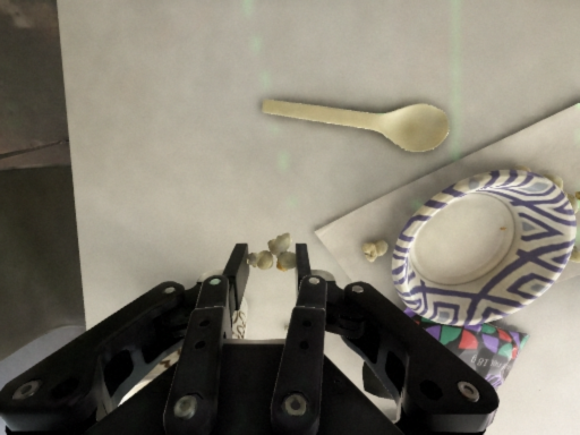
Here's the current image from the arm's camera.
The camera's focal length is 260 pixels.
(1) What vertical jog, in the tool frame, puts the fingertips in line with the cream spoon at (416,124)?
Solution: Up 7.7 centimeters.
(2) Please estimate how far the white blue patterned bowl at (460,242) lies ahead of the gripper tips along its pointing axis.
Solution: Approx. 8.5 centimeters.
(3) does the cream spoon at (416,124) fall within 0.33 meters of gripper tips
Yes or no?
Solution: Yes.
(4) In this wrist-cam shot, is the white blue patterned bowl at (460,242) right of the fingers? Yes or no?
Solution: Yes.
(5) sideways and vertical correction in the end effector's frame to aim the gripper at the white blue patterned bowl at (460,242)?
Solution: Right 17.9 centimeters and down 3.3 centimeters.
